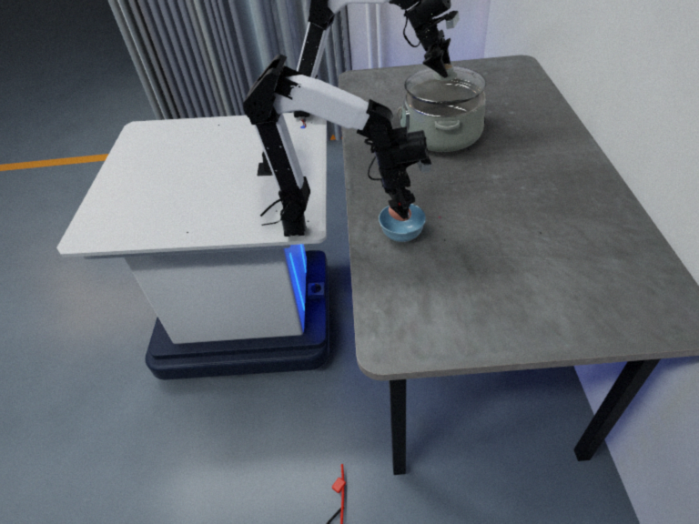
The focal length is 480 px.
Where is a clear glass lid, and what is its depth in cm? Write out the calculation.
Location: (455, 86)
Opposite edges: (404, 84), (486, 84)
Size in the image = 486 - 404 = 82 px
Actual size ≈ 23.9 cm
Depth = focal length · actual size / size in the image = 480 · 23.9 / 82 = 139.9 cm
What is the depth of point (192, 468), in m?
1.643
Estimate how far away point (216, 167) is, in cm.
150.9
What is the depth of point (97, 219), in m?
1.357
